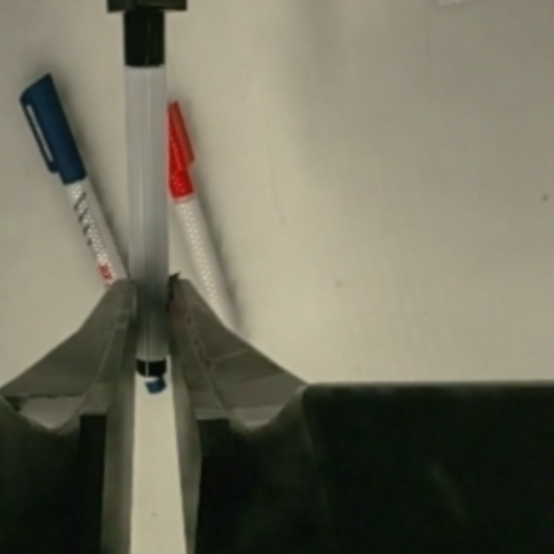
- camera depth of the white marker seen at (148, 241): 14 centimeters.
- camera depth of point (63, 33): 22 centimeters.
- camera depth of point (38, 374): 8 centimeters.
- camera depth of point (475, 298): 24 centimeters.
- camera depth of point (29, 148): 24 centimeters.
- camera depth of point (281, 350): 26 centimeters.
